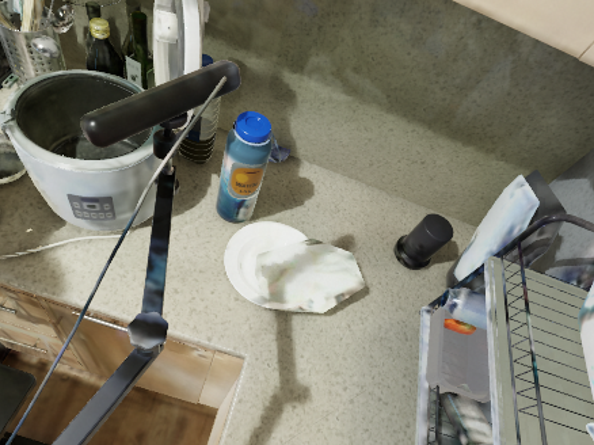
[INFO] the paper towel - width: 234 mm
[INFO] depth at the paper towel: 892 mm
